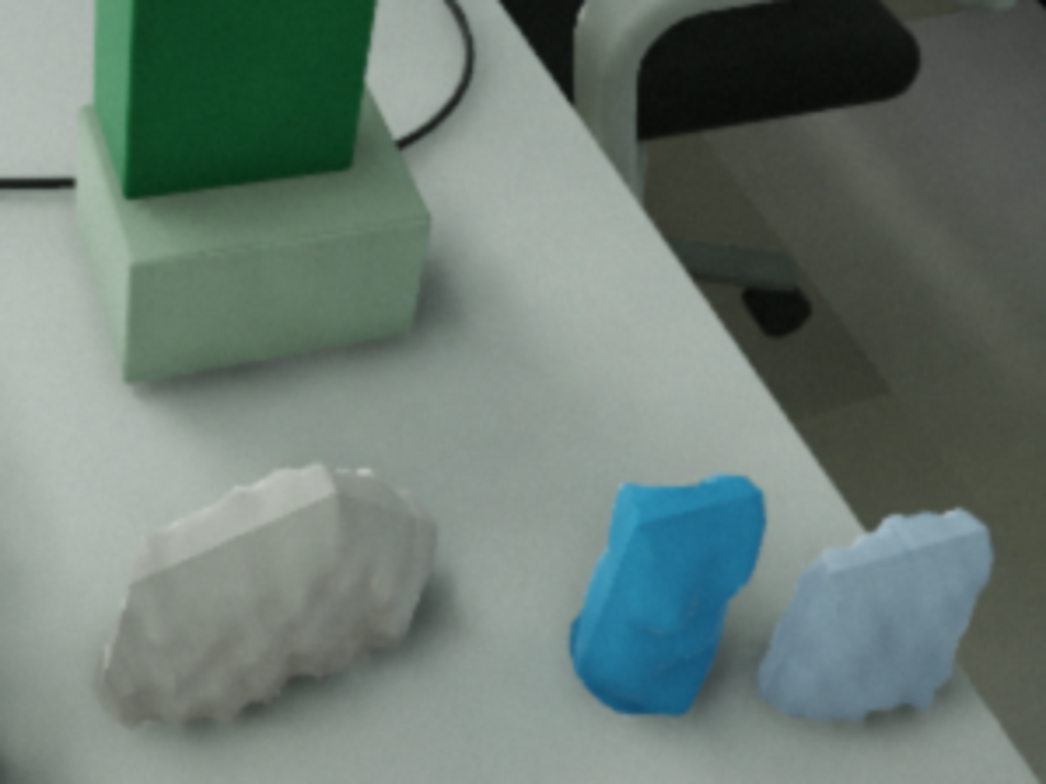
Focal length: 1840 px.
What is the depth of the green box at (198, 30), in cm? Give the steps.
Real size: about 9.2 cm
Endpoints: (95, 36), (373, 20)
Size in pixels = sqrt((373 - 95)^2 + (36 - 20)^2) = 278 px
Depth = focal length * real size / size in pixels = 1840 * 9.2 / 278 = 60.9 cm
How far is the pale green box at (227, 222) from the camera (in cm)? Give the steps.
Real size: about 12.0 cm
Endpoints: (84, 248), (419, 189)
Size in pixels = sqrt((419 - 84)^2 + (248 - 189)^2) = 340 px
Depth = focal length * real size / size in pixels = 1840 * 12.0 / 340 = 64.9 cm
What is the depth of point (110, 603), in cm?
56.2
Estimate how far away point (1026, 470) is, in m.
1.694
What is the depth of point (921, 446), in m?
1.689
